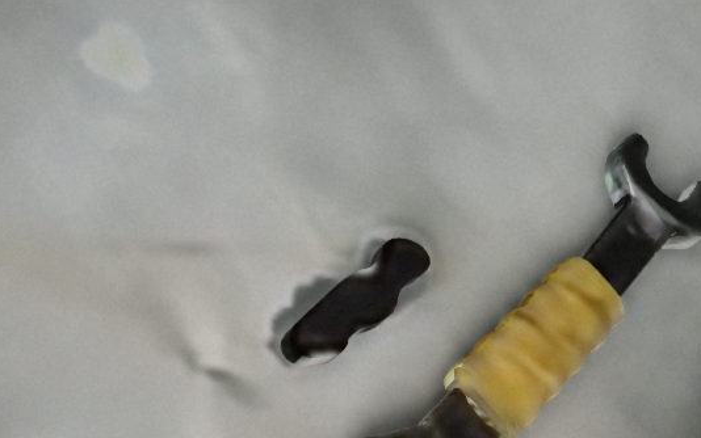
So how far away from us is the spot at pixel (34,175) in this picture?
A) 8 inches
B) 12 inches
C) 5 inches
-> A
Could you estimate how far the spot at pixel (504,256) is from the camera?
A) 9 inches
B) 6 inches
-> A
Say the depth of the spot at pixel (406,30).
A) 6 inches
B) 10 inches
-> B
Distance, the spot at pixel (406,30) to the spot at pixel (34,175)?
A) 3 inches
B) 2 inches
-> A
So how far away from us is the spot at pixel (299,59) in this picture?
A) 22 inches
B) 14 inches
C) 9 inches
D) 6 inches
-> C
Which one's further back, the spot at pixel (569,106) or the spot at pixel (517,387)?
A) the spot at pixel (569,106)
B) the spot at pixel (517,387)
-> A
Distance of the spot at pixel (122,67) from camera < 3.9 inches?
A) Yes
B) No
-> B
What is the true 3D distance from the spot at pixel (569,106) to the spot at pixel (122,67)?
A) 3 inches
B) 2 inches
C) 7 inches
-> A
